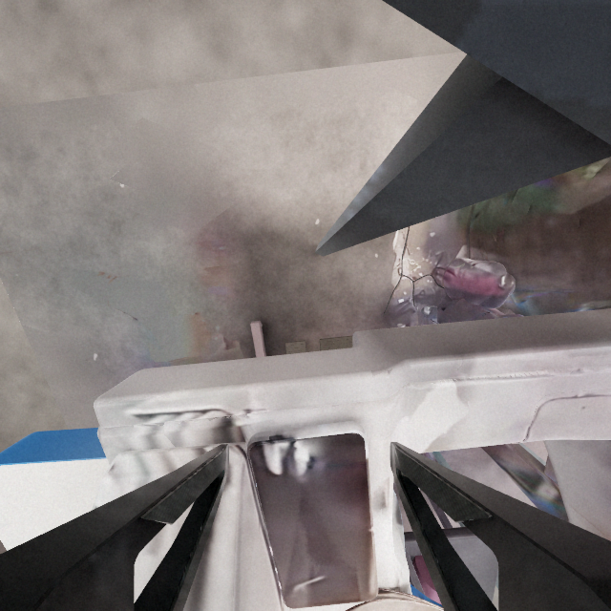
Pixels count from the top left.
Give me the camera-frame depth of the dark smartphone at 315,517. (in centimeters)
Roughly 12.9 centimeters
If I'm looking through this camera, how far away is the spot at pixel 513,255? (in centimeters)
Roughly 65.8 centimeters
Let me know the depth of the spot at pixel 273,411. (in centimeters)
Roughly 12.6 centimeters
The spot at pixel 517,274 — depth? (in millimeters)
Roughly 664 millimeters
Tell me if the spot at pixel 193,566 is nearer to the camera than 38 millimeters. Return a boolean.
False
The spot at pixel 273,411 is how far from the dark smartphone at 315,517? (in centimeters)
Roughly 7.9 centimeters
